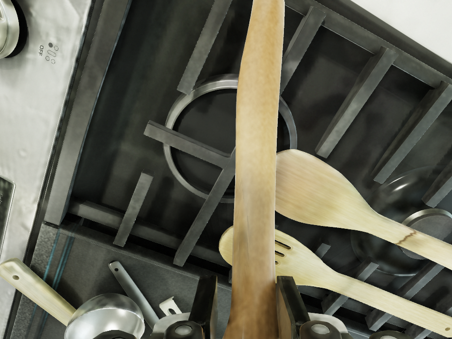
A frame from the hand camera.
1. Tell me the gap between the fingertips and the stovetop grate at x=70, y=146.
It measures 19.6 cm.
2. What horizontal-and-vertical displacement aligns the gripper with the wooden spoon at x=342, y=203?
Move 8.8 cm to the right and 0.7 cm up.
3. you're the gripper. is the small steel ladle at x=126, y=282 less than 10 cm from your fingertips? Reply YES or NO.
NO.
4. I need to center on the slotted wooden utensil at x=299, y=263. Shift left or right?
I'd say right.
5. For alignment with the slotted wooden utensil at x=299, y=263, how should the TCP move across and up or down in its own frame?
The sideways and vertical offset from the gripper's axis to the slotted wooden utensil at x=299, y=263 is 5.9 cm to the right and 5.9 cm down.
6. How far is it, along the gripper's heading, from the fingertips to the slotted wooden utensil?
Looks like 17.7 cm.
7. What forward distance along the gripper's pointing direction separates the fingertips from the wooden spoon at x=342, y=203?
Close to 14.7 cm.
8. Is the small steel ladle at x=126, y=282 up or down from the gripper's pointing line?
In the end effector's frame, pointing straight at the small steel ladle at x=126, y=282 requires the gripper to move down.
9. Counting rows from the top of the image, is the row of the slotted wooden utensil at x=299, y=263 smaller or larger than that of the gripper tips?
The row number is smaller for the slotted wooden utensil at x=299, y=263.
